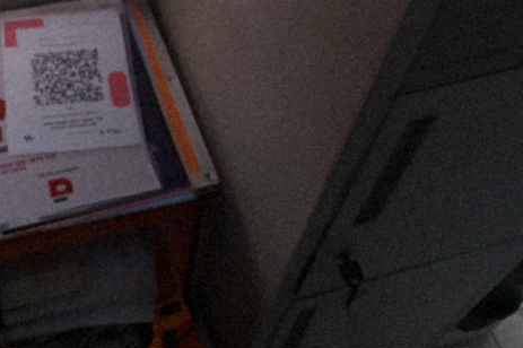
Is the notice at (60,87) more than 30 centimeters wide, edge to edge? Answer in JSON.
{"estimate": false}
Which object lies further away from the lens, the papers at (185,197) or the locker door at (421,290)? Answer in JSON.
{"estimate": "locker door"}
